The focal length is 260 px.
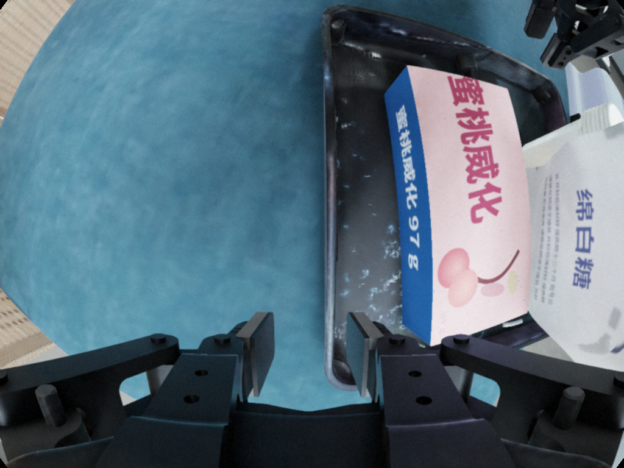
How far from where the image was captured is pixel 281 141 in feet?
0.60

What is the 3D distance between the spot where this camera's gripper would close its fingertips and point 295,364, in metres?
0.10

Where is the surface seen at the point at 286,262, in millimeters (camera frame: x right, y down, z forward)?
(-18, 20, 184)

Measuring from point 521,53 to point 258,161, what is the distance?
1.200 ft

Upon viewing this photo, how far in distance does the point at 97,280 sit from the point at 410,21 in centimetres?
33.1

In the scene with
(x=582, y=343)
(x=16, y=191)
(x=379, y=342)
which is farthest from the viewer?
(x=16, y=191)

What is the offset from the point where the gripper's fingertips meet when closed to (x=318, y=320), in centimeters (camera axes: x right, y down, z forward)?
(0.5, 1.9, 8.1)

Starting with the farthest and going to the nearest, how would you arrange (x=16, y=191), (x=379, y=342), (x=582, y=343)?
(x=16, y=191), (x=582, y=343), (x=379, y=342)

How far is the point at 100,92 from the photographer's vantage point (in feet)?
0.53

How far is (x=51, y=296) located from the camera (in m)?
0.16

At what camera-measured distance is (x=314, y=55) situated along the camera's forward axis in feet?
0.60

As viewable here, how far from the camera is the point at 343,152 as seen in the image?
180mm

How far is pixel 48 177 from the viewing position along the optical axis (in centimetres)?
15.8

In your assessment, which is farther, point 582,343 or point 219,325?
point 219,325

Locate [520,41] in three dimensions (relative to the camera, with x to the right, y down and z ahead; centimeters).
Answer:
(28.7, -26.5, 21.2)

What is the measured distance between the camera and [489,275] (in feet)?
0.48

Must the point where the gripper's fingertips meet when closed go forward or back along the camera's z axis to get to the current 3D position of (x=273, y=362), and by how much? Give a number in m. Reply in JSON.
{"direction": "forward", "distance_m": 0.078}

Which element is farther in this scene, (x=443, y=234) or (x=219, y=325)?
(x=219, y=325)

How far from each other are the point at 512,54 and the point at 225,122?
0.35 metres

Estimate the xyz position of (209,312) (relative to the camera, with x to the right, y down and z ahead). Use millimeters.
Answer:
(-75, 57, 179)

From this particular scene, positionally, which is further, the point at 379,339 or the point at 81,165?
the point at 81,165

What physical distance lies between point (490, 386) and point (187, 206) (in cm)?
34.2

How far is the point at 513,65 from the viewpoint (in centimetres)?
17.2

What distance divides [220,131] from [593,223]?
262 mm

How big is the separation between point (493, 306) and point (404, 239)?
82 mm

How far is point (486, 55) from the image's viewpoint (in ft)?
0.56

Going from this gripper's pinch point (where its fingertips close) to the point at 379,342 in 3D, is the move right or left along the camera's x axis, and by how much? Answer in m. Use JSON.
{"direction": "right", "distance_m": 0.020}
